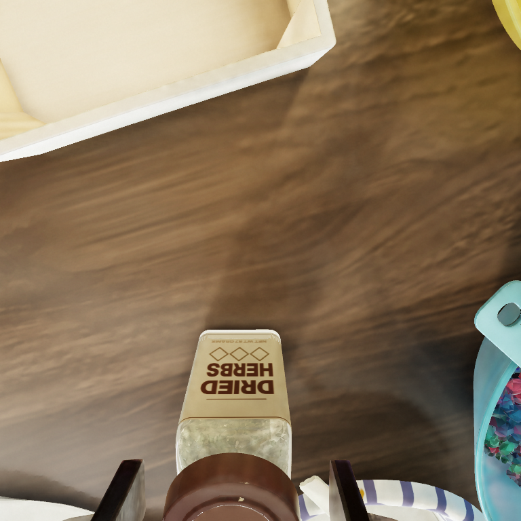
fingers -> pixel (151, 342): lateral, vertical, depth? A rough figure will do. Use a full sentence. The hand-frame displacement from the fingertips to pixel (151, 342) is 0.05 m to the left, 0.03 m up and 0.08 m forward.
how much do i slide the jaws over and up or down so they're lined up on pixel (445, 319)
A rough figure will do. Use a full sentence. The horizontal and vertical correction to target pixel (445, 319) is 0.11 m to the right and 0.04 m up.
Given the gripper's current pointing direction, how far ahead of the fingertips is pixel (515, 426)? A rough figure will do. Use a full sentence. The forward offset of pixel (515, 426) from the gripper's fingertips along the approach axis is 0.04 m.
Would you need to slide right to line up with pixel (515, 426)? yes
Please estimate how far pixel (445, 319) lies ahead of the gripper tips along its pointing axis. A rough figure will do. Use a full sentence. The remaining forward travel before the fingers are even with pixel (445, 319) is 0.08 m.
